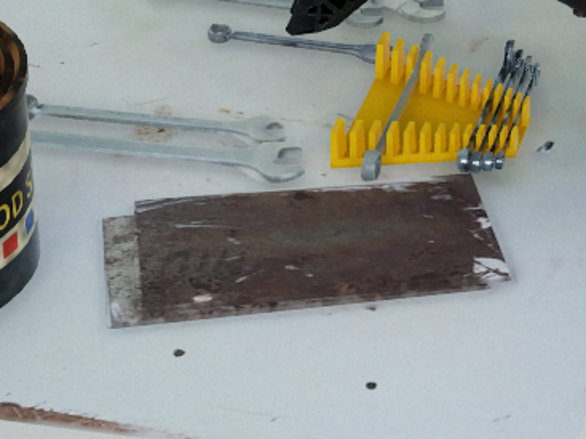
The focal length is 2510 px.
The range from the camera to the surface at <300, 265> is 1.34 m.
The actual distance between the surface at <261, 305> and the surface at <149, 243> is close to 0.08 m.
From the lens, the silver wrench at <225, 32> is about 1.54 m away.
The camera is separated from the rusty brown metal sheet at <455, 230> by 1.36 m.
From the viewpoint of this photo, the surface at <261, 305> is 1.31 m away.
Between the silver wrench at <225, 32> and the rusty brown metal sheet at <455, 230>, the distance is 0.25 m.
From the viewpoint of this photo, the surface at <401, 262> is 1.34 m away.
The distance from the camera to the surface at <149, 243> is 1.36 m.
